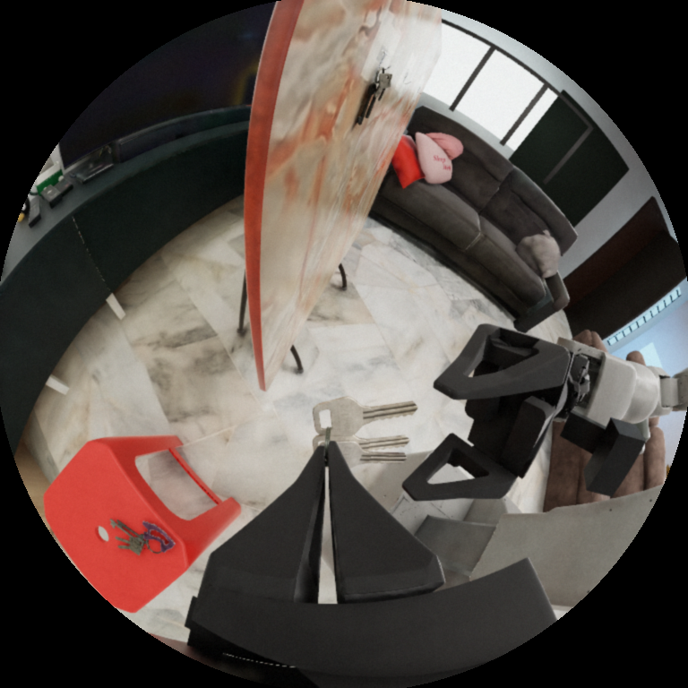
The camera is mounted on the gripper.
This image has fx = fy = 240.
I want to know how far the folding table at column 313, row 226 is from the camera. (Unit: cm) 33.1 cm.
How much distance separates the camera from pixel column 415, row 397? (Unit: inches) 40.5 in.
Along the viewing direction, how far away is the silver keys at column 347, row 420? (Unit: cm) 11.0 cm.
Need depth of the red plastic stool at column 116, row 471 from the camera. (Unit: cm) 22.9 cm.
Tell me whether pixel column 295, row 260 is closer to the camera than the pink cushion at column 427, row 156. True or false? True.
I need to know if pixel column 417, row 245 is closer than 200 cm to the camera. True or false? True.
